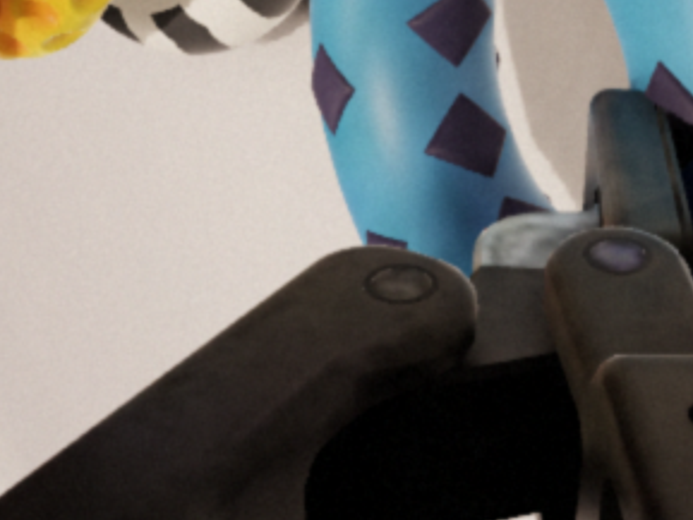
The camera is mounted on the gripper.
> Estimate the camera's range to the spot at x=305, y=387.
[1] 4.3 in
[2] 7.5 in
1
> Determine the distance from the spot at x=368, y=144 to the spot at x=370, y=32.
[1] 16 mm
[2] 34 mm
1
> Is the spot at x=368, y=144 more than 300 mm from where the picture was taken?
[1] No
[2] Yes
1
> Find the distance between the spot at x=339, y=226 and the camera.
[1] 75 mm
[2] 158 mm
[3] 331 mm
3
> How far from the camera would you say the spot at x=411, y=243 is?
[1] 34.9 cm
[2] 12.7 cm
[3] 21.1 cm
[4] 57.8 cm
3
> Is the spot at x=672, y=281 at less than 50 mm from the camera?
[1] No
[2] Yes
1
